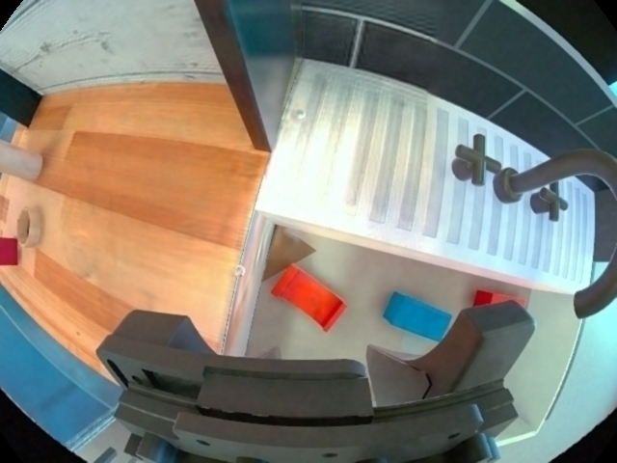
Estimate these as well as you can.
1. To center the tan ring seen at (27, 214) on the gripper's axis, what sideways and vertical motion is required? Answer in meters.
left: 0.30 m, then up: 0.09 m
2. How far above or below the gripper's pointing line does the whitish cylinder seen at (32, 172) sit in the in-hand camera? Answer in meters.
up: 0.13 m
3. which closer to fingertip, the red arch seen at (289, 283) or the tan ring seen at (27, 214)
the red arch
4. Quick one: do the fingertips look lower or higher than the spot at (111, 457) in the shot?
higher
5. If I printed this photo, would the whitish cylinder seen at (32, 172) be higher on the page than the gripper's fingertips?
yes
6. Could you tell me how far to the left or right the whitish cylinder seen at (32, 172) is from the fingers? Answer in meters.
left: 0.29 m
